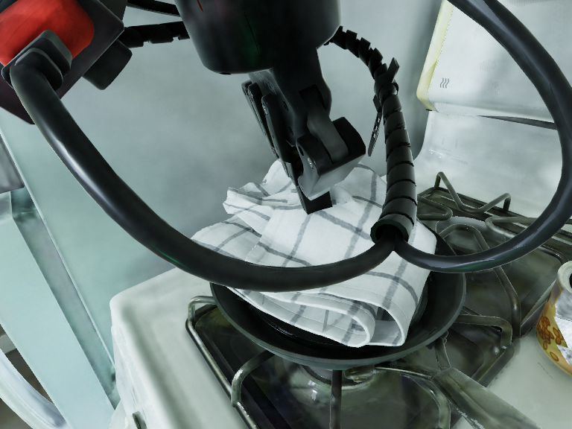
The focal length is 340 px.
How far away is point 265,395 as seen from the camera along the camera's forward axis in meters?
0.289

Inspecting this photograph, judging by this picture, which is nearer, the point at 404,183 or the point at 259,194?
the point at 404,183

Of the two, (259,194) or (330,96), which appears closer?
(330,96)

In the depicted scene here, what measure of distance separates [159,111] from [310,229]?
0.703 feet

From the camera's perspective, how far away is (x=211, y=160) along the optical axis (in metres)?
0.408

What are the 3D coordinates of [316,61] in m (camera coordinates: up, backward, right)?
(0.069, -0.154, 0.014)

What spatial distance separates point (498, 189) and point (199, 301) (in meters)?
0.475

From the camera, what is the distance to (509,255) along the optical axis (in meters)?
0.086

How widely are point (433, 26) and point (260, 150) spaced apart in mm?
375

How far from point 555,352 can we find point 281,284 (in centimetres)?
31.7

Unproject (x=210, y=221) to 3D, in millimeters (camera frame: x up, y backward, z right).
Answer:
(-9, -441, -98)

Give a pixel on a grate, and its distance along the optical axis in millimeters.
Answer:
[237, 404], 258 millimeters

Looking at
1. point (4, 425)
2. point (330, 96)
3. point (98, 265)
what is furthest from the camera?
point (4, 425)

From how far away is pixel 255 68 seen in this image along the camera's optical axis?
0.492 ft

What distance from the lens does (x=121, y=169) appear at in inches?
13.77

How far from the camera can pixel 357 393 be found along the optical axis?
0.923ft

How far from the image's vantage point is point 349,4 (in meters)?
0.443

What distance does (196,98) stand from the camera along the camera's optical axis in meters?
0.369
